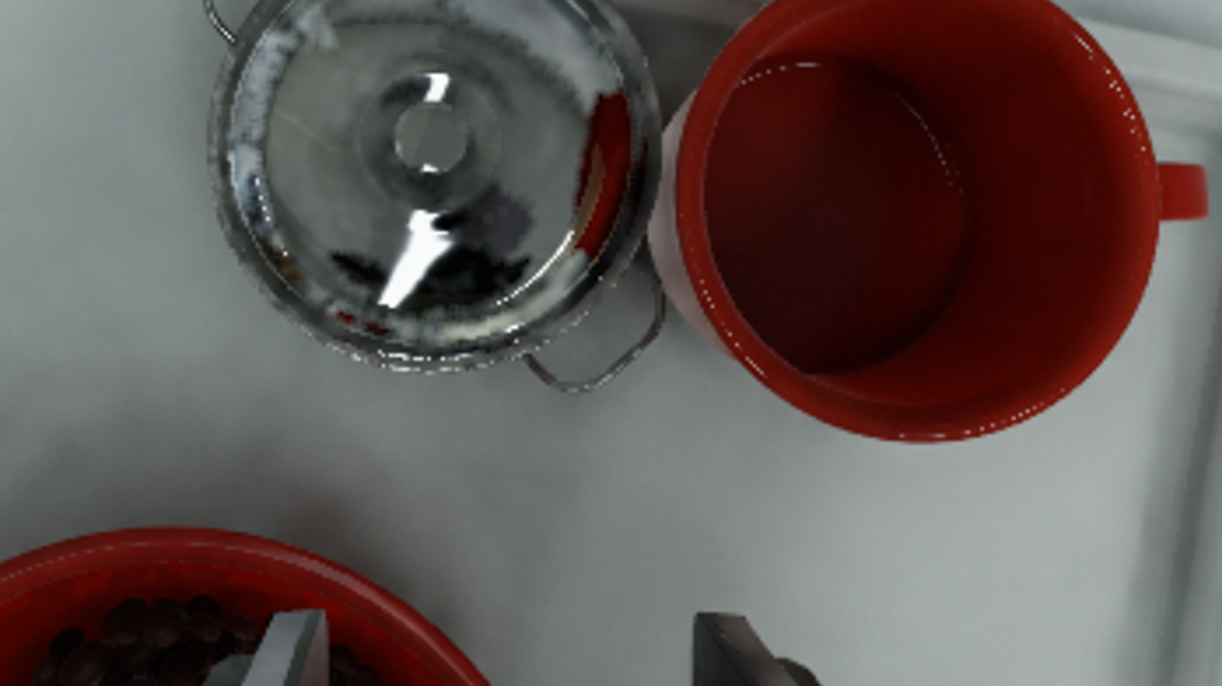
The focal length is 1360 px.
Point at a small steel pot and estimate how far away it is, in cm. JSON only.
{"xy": [628, 40], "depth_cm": 29.6}
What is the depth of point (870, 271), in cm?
33.0
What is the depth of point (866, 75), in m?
0.33
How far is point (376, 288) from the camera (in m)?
0.28
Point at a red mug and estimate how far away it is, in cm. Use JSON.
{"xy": [870, 246], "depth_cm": 33.0}
